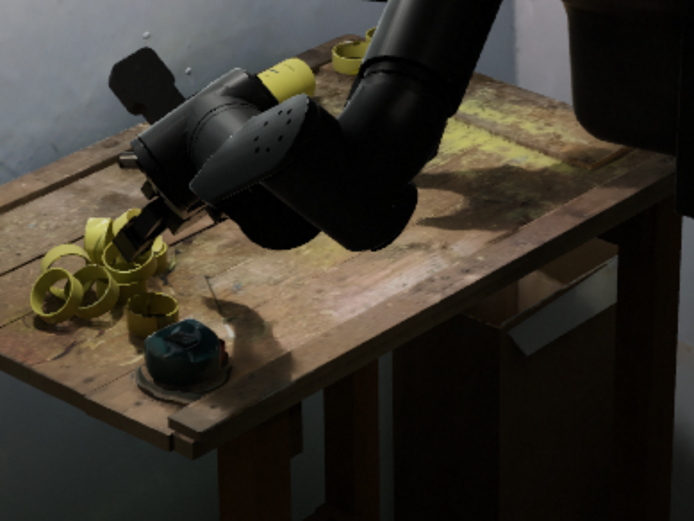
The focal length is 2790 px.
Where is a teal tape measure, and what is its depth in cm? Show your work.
Position in the image: (191, 345)
Endpoints: (148, 370), (221, 339)
Apparent size = sqrt((221 - 148)^2 + (370 - 339)^2) = 79 px
Actual size ≈ 7.5 cm
Depth = focal length * actual size / apparent size = 2790 * 7.5 / 79 = 264.9 cm
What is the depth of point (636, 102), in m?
2.46
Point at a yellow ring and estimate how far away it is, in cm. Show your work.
Position in the image: (141, 323)
Endpoints: (126, 314), (178, 314)
Apparent size = 178 - 126 = 52 px
Actual size ≈ 5.0 cm
Depth = focal length * actual size / apparent size = 2790 * 5.0 / 52 = 268.3 cm
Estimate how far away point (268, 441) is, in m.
2.62
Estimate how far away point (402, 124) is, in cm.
215.1
